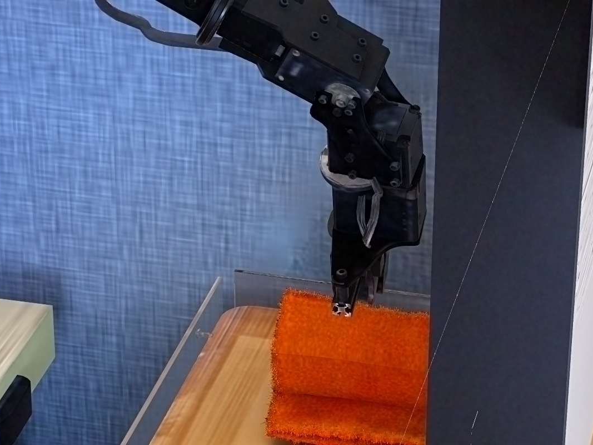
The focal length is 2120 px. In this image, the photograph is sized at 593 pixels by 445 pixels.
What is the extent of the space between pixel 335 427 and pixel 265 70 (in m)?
0.246

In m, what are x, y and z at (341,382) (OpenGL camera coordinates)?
(0.027, -0.094, -1.247)

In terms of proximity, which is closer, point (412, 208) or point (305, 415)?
point (412, 208)

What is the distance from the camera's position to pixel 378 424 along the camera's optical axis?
4.059 feet

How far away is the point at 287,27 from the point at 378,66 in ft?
0.170

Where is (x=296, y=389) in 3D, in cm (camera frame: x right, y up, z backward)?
(0.0, -9.9, -125.6)

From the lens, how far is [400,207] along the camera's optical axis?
1.139 m

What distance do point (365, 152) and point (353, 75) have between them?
0.050 m

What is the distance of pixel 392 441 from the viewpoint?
122.9 centimetres

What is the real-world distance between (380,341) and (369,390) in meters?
0.032

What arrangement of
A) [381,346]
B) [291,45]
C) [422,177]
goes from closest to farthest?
[291,45] < [422,177] < [381,346]

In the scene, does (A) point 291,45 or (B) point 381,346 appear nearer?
(A) point 291,45

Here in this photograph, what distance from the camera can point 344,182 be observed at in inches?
44.48

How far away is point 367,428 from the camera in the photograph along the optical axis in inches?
48.57

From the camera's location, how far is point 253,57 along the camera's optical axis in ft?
3.593

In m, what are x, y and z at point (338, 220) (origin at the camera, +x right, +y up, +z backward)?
(0.023, 0.001, -1.159)

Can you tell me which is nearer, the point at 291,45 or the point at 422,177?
the point at 291,45

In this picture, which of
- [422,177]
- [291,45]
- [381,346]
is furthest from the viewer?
[381,346]

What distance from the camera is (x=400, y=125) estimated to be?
3.629 feet

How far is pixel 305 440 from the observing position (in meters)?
1.242

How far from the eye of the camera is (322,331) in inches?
48.85

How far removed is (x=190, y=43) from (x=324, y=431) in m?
0.247

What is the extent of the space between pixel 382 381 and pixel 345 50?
0.241 m
